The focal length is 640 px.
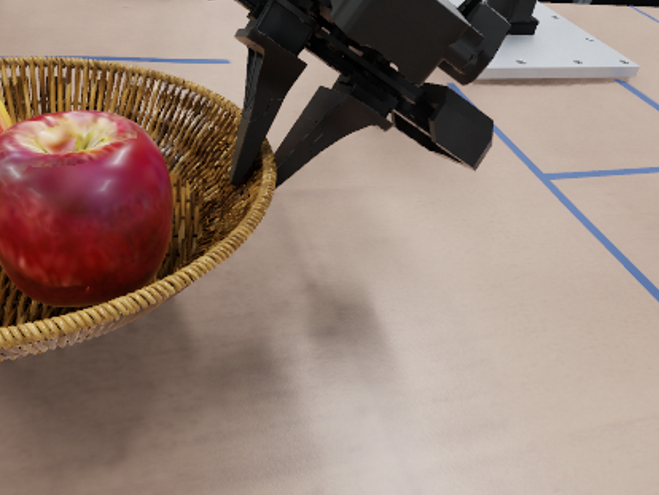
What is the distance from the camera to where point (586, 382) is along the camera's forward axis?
38.0cm

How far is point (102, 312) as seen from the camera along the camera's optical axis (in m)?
0.225

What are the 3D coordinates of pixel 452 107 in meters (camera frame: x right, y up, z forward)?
(0.062, 0.071, 0.317)

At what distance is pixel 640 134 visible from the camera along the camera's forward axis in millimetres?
668

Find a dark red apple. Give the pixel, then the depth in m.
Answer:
[75, 188], 0.233 m

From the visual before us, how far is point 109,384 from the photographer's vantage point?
0.332 metres

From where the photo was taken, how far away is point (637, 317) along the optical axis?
43.4 centimetres

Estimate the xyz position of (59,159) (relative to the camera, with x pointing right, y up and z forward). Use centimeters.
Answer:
(-10.0, 3.3, 23.5)

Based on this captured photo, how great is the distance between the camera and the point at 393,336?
0.388 m

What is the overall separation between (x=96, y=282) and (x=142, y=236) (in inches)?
1.06

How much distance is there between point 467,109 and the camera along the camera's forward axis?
324 mm

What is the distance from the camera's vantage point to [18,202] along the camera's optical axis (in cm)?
23.1

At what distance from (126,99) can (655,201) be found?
0.448 meters

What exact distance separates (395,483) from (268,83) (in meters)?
0.202
